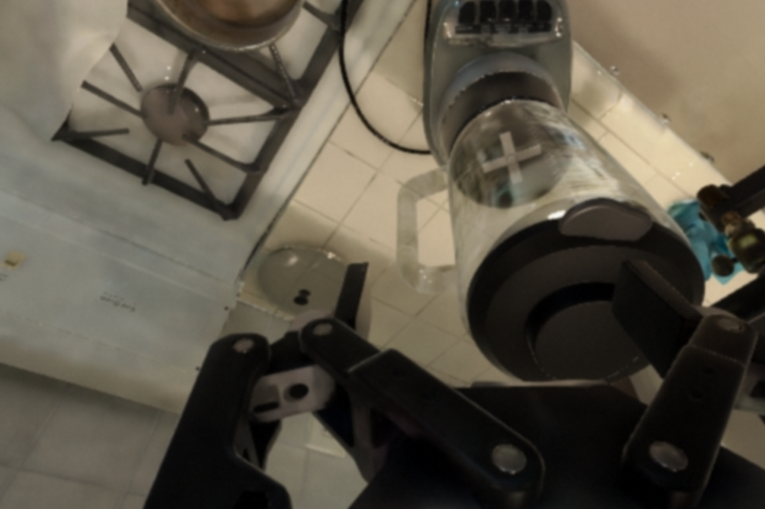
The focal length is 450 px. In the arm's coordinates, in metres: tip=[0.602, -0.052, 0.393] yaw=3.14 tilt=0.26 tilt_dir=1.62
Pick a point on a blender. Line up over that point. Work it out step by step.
Blender: pixel (539, 38)
Where the gripper would land: (434, 20)
Gap right in the image ≈ 0.100 m
Gap up in the image ≈ -0.013 m
Image right, in the arm's axes = (cos(yaw), sin(yaw)) = (cos(3.14), sin(3.14)) = (-1.000, 0.002)
Image up, in the arm's axes = (-sin(yaw), cos(yaw)) = (-0.002, -1.000)
Move = gap right × image right + gap up × image up = 0.100 × (-1.000, 0.002) + (-0.013) × (-0.002, -1.000) = (-0.100, 0.013) m
Goal = tip + move = (0.602, -0.052) + (-0.100, 0.013) = (0.502, -0.039) m
Length of the move = √((-0.100)² + 0.013²) = 0.101 m
Already lined up (within 0.02 m)? 0.101 ≥ 0.02, so no
